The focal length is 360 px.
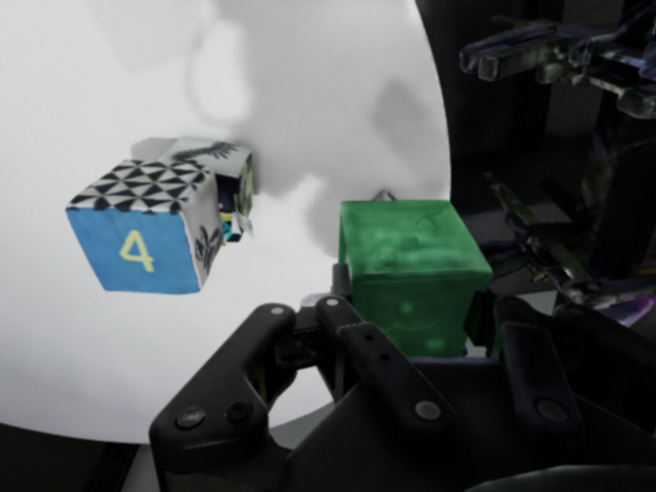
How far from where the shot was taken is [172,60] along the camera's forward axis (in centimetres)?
33.3

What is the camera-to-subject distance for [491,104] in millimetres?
1036

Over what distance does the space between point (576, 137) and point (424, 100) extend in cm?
101.7

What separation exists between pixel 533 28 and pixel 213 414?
1.268ft

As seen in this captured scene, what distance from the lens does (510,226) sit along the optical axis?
485mm

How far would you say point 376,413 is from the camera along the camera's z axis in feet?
0.258

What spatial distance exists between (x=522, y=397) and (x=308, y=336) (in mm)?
64

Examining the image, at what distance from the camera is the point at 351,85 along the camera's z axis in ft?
1.122

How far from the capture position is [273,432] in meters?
1.188

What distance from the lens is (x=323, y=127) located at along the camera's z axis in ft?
1.199

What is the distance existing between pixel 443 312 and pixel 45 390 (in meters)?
0.755

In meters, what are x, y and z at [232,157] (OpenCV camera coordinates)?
(-0.090, -0.084, 0.340)

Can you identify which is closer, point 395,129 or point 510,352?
point 510,352

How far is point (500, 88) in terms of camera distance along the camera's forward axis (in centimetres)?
101.1

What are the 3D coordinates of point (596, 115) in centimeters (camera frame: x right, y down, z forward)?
(80.3, -39.1, 104.5)

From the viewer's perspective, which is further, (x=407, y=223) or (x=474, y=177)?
(x=474, y=177)

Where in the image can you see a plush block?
(132,208)
